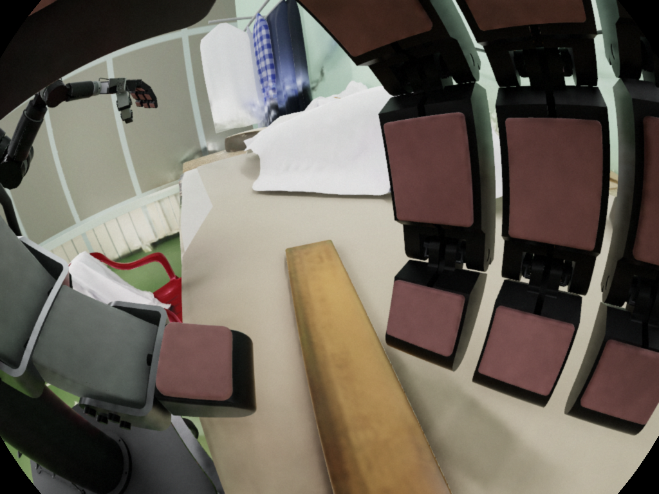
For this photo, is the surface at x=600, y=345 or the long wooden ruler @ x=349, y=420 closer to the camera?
The surface at x=600, y=345

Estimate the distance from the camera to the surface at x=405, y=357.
4.2 in

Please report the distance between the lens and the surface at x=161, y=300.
39.1 in

